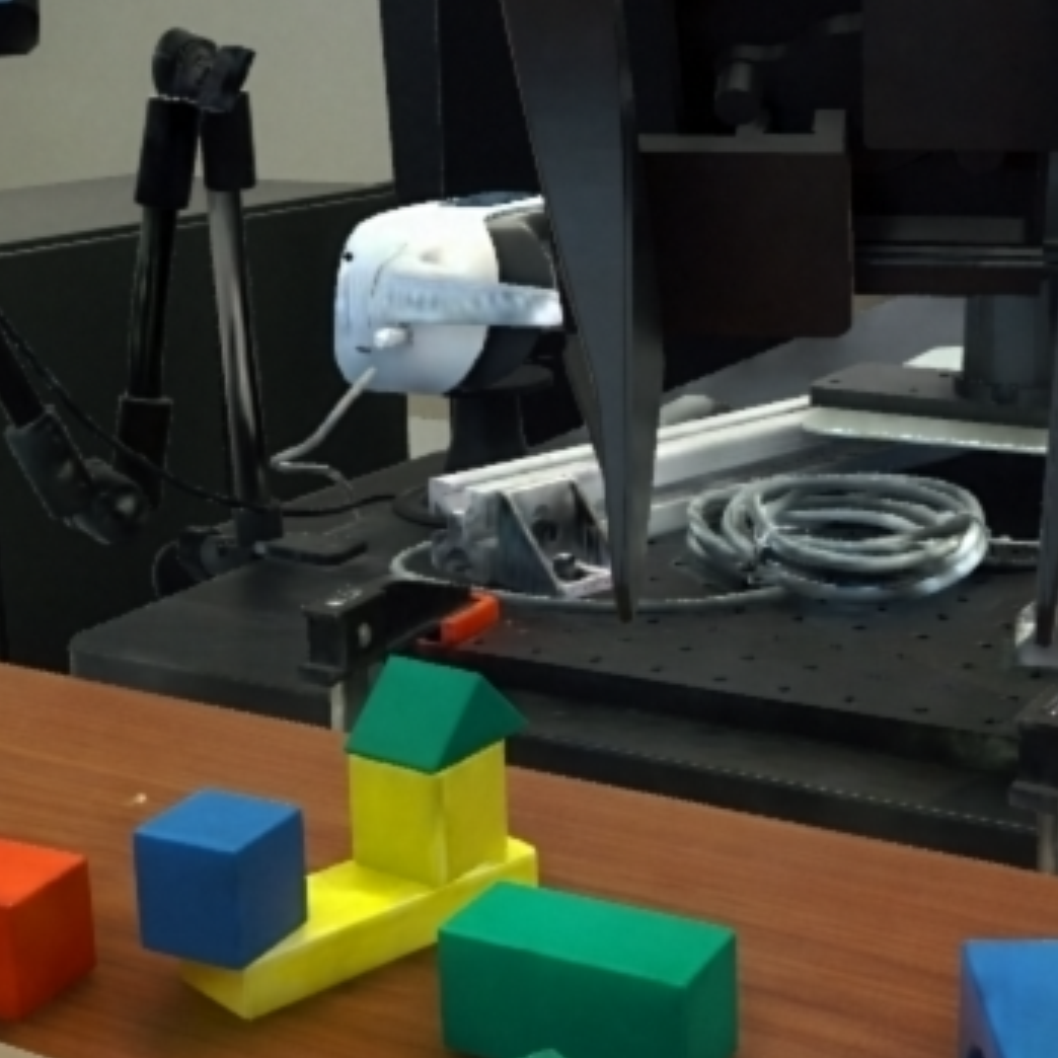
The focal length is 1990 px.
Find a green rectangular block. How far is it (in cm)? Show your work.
Location: (612, 962)
Edges: (437, 961), (738, 1025)
Apparent size = sqrt((738 - 437)^2 + (1025 - 961)^2) = 308 px
Actual size: about 6.7 cm
Distance = focal length * actual size / apparent size = 1990 * 6.7 / 308 = 43.3 cm
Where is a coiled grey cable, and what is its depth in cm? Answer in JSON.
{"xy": [962, 536], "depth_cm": 82.0}
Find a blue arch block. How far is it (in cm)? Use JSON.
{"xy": [1016, 1047], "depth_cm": 38.1}
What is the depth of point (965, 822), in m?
0.628
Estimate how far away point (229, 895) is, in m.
0.443
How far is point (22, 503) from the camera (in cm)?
214.3
